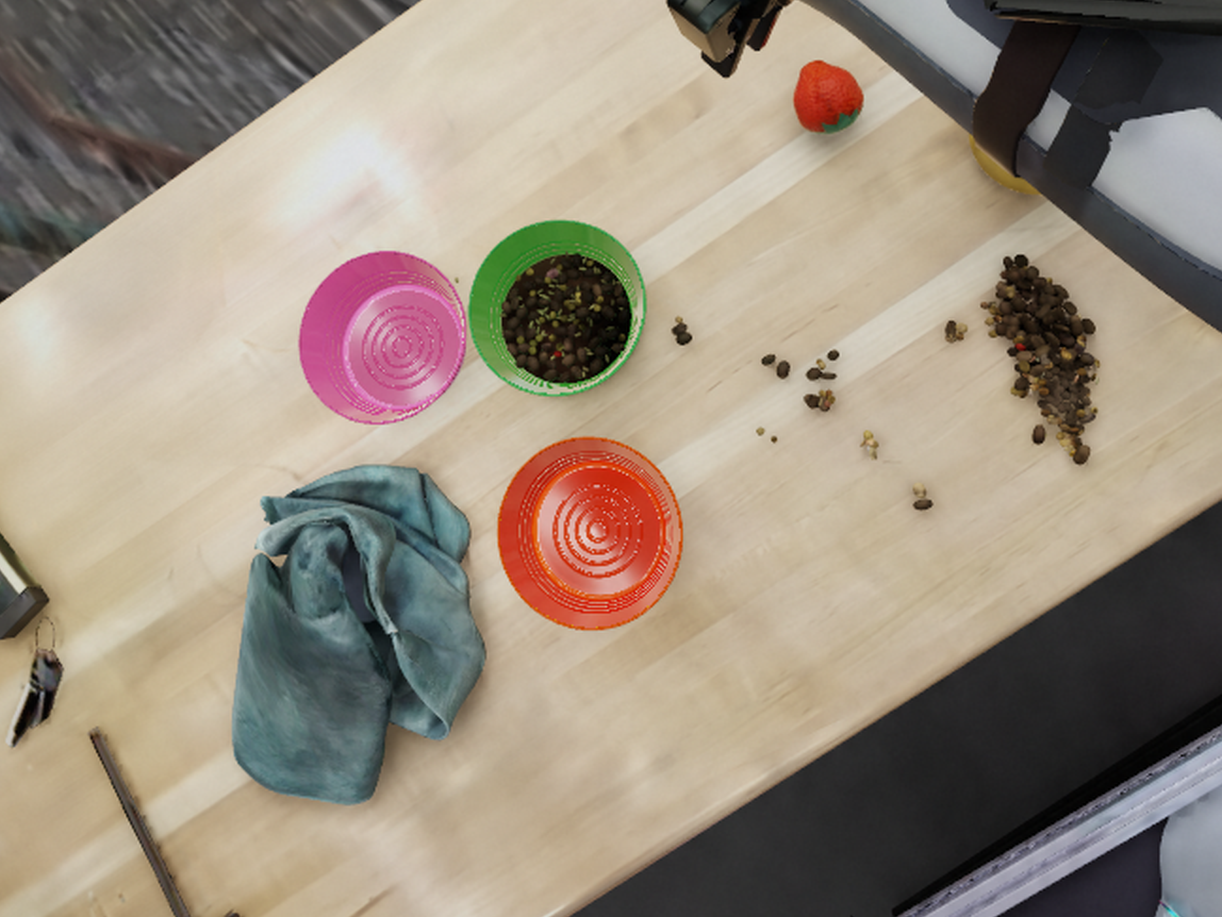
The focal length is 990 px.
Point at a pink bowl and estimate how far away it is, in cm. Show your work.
Position in the image: (404, 361)
Opposite edges: (381, 250), (381, 424)
Span in pixels = 424 - 250 = 174 px
Actual span ≈ 11.8 cm
Distance from the camera = focal length × actual span / span in pixels = 990 × 11.8 / 174 = 67.1 cm
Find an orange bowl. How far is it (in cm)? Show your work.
Position in the image: (596, 563)
Opposite edges: (590, 435), (590, 630)
Span in pixels = 630 - 435 = 195 px
Actual span ≈ 12.0 cm
Distance from the camera = focal length × actual span / span in pixels = 990 × 12.0 / 195 = 60.9 cm
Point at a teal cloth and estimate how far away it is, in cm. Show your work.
Position in the image: (308, 693)
Opposite edges: (343, 805), (386, 464)
Span in pixels = √((386 - 343)² + (805 - 464)²) = 344 px
Actual span ≈ 22.2 cm
Distance from the camera = focal length × actual span / span in pixels = 990 × 22.2 / 344 = 63.9 cm
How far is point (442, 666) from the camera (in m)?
0.634
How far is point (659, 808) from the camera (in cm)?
63.4
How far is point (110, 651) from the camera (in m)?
0.722
